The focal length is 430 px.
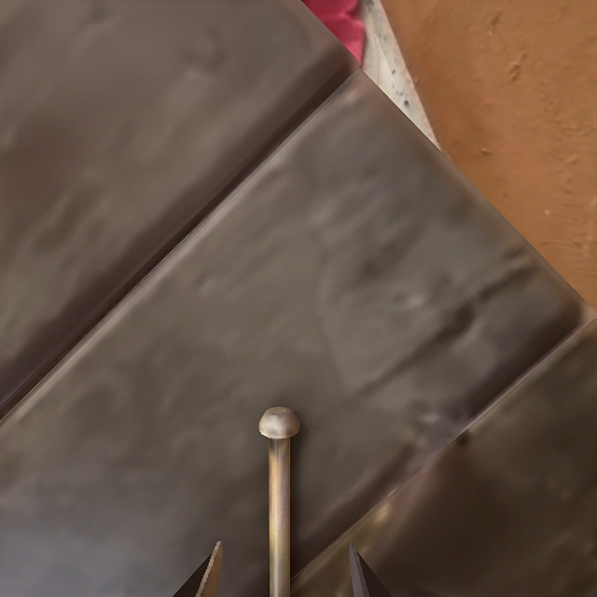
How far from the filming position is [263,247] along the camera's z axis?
3.98 inches

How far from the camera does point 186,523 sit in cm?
10.8

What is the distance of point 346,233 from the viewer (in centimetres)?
10.0

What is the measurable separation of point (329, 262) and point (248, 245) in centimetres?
1.9

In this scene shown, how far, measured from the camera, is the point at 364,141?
0.322 feet

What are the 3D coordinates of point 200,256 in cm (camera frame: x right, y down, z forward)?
(-2.3, -1.0, 10.1)

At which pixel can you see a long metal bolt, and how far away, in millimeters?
(282, 418), 98 millimeters

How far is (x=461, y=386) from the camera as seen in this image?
10.3cm

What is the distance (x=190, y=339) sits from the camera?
0.10m

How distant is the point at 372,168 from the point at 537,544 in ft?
0.33

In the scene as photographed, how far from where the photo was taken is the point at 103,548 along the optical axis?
109 millimetres

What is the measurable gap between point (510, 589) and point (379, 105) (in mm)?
124

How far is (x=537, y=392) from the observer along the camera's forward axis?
10.4 cm

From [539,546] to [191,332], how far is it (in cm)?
10.2

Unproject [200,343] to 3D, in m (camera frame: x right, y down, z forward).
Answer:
(-0.024, 0.011, 0.104)
